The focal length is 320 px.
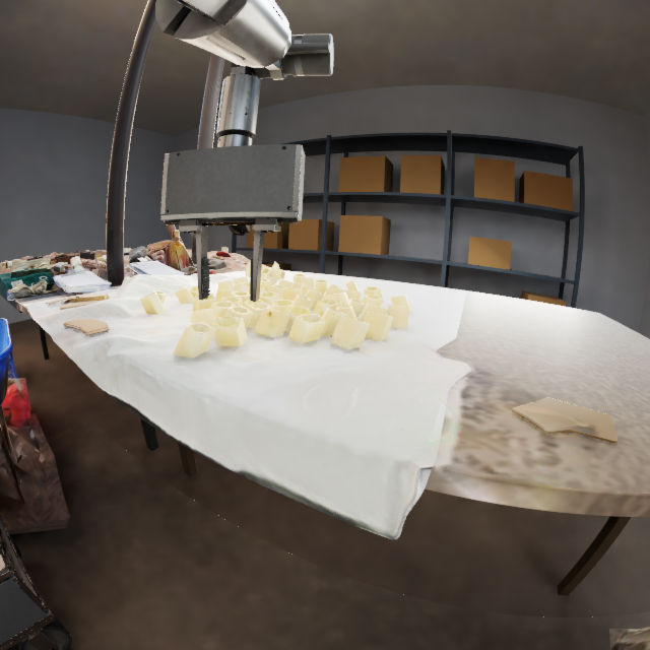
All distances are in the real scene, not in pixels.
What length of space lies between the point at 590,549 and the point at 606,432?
27.66 inches

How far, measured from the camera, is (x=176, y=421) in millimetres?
254

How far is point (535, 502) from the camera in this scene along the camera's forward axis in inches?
5.96

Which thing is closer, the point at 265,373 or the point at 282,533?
the point at 265,373

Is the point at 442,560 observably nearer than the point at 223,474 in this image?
Yes

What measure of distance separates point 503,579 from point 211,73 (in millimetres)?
2218

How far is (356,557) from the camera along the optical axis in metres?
0.747

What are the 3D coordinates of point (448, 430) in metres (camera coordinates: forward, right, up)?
(0.221, 0.094, -0.080)

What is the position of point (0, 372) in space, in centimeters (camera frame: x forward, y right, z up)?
(47.3, -78.7, -11.5)

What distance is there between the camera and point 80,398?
1419 millimetres

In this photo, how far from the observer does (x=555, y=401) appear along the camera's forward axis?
0.253 m

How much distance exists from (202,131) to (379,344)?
4.299ft

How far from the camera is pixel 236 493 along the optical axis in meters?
0.981

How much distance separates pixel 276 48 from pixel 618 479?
432mm

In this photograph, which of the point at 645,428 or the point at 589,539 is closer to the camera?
the point at 645,428

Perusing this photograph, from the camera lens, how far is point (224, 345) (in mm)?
378

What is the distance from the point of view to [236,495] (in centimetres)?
97.1
